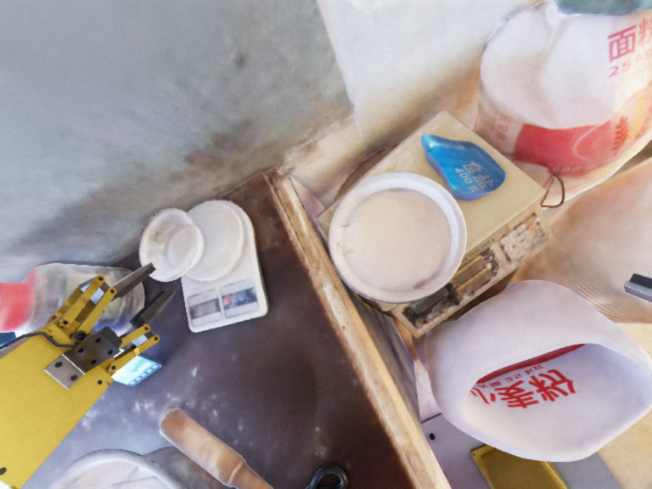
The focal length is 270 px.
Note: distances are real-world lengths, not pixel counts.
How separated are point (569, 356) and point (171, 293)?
71.3cm

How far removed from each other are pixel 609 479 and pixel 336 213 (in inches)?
44.13

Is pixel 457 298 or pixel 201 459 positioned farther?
pixel 457 298

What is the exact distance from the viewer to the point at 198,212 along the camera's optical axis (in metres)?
0.48

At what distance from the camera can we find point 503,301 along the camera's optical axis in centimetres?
47.0

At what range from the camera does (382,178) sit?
437 millimetres

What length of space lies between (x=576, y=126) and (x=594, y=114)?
0.91 inches

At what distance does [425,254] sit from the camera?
1.349 feet

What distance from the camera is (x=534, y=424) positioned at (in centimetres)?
45.8

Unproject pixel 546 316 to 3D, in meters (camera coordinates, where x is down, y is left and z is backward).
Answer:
(0.114, -0.349, -0.432)

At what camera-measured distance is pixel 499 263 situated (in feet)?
1.59

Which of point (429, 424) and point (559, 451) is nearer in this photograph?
point (559, 451)

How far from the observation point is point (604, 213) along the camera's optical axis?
1.527 ft

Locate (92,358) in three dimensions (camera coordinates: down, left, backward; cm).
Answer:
(10.8, 22.1, -25.7)

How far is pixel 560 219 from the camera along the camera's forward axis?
57.1cm

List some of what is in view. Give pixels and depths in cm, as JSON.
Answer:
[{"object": "white sack", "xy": [567, 393], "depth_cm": 46.7}, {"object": "kitchen scale", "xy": [239, 289], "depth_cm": 45.6}, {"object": "wooden rolling pin", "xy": [180, 434], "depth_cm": 43.8}, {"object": "white bowl", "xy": [398, 226], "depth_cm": 43.3}, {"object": "blue plastic packet", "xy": [469, 175], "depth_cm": 41.1}, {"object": "small white container", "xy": [171, 247], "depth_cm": 48.6}]

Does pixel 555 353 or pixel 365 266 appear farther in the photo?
pixel 555 353

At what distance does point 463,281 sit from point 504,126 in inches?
11.45
